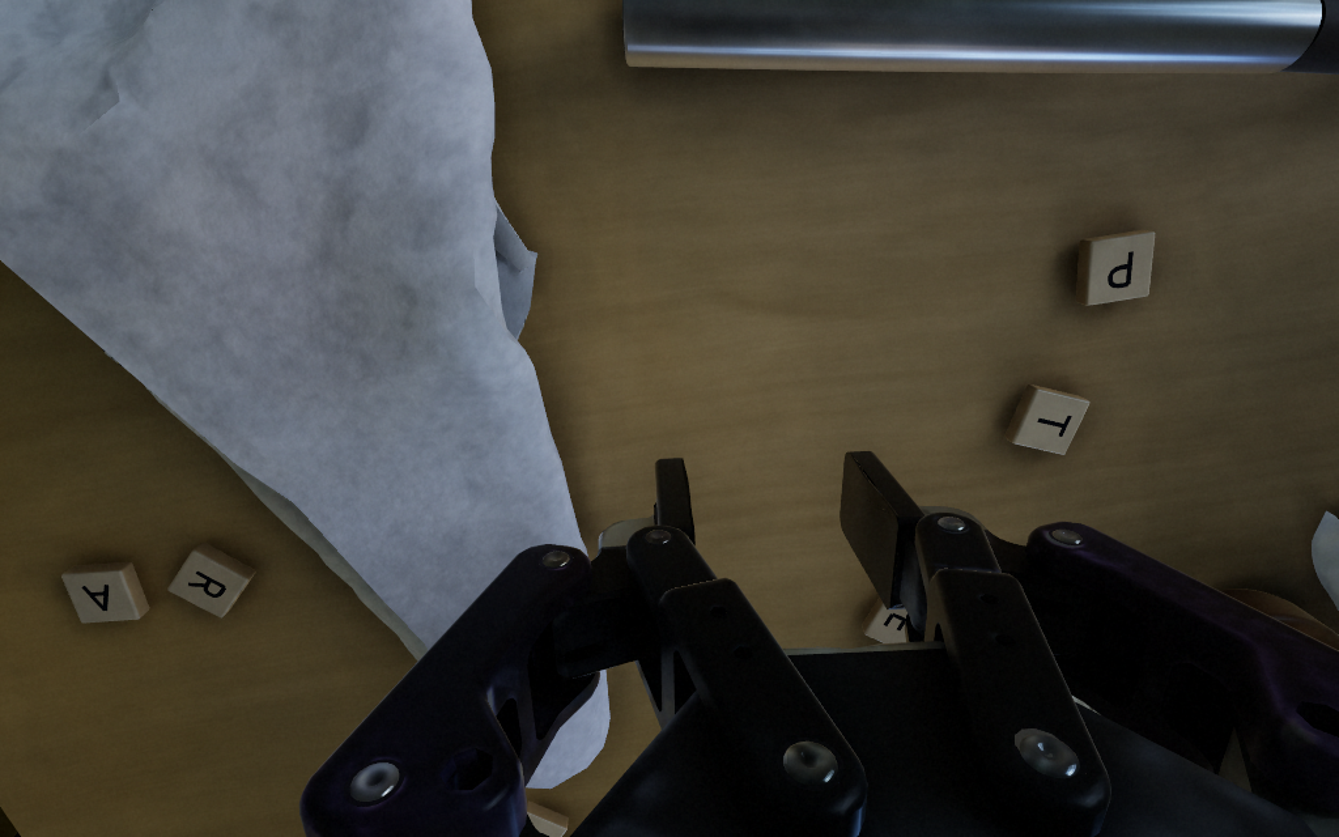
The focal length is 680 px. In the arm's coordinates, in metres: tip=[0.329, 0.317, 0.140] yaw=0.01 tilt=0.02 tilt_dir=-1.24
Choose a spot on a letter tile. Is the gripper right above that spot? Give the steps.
Letter tile: at (1129, 276)
Going straight down, the gripper lands at: (735, 420)
Offset right in the picture ≈ 0.114 m
Offset up in the picture ≈ 0.043 m
Picture right, in the arm's axes = (cos(yaw), sin(yaw)) = (cos(0.01), sin(0.01)) = (1.000, 0.010)
Picture up, in the arm's axes = (-sin(yaw), cos(yaw)) = (-0.010, 1.000)
Move = offset right × picture right + offset up × picture up = 0.114 × (1.000, 0.010) + 0.043 × (-0.010, 1.000) = (0.114, 0.044) m
New position = tip + move = (0.329, 0.317) + (0.114, 0.044) = (0.443, 0.361) m
Distance to move = √(0.114² + 0.044²) = 0.122 m
Lined up (within 0.02 m)? 0.122 ≥ 0.02, so no
